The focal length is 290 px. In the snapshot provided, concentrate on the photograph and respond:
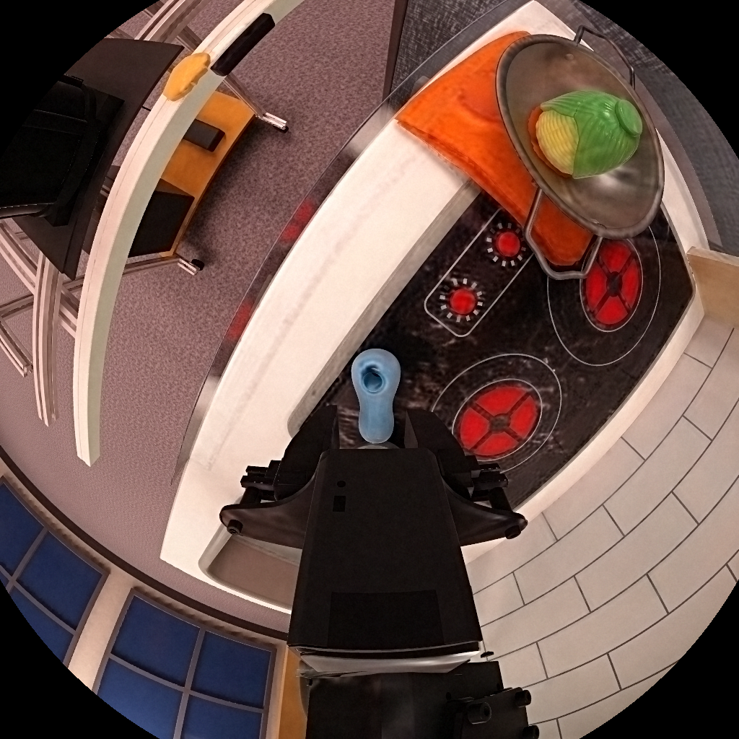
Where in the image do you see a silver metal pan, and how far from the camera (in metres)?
[618, 199], 0.090 metres

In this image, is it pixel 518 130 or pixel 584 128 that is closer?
pixel 584 128

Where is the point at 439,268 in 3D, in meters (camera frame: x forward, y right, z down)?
(0.127, 0.032, -0.047)

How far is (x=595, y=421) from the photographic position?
0.549ft

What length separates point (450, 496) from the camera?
2.88 inches

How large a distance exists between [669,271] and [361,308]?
8.59 inches

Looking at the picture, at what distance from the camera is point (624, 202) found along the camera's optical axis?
8.8cm

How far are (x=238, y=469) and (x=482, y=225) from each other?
0.686ft

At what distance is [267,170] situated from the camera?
613 mm

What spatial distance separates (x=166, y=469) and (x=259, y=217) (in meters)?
1.130

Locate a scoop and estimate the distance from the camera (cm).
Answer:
(374, 421), 13.6 cm

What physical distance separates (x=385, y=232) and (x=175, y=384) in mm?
1024

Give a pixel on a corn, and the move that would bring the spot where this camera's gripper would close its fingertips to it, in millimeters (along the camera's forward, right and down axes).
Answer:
[580, 149], offset (-70, 81, -113)

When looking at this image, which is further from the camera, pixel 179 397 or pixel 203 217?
pixel 179 397

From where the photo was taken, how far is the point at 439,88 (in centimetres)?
8.7

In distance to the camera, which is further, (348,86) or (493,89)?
(348,86)

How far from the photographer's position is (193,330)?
793 millimetres

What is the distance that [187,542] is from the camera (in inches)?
9.27

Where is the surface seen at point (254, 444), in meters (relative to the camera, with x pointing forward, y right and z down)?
(0.173, -0.074, 0.048)

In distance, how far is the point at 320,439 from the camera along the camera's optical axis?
10.6 centimetres
